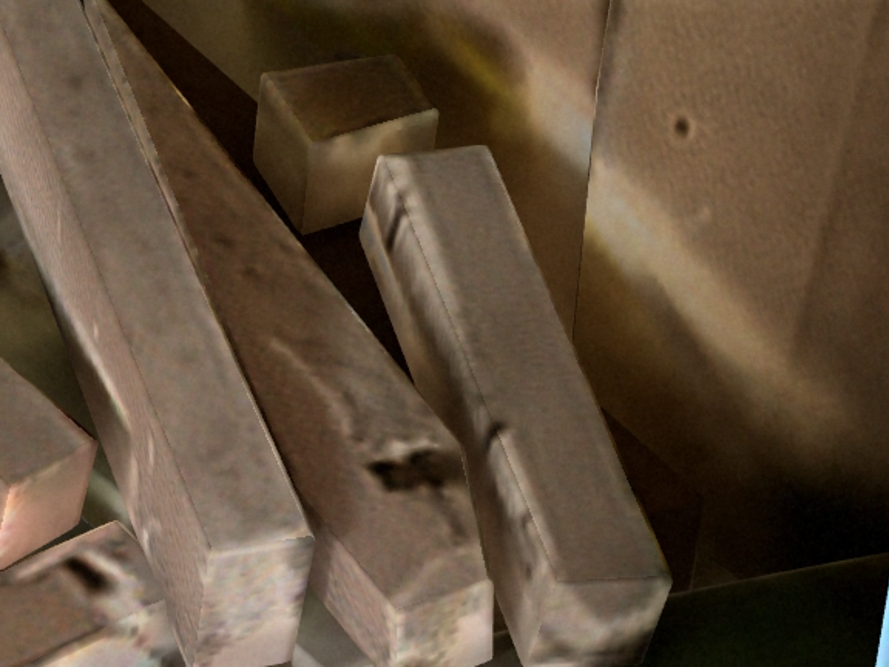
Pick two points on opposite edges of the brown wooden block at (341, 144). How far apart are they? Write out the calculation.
Actual span ~ 3.7 cm
Endpoints: (253, 157), (436, 131)
Span in pixels = sqrt((436 - 253)**2 + (157 - 131)**2) = 185 px
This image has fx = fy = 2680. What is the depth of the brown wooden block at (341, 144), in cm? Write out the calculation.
Depth = focal length * actual span / span in pixels = 2680 * 3.7 / 185 = 53.6 cm
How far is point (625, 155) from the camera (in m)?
0.465
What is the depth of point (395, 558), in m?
0.406
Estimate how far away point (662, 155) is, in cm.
45.7
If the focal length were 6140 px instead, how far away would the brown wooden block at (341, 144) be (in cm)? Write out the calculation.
Depth = focal length * actual span / span in pixels = 6140 * 3.7 / 185 = 122.8 cm
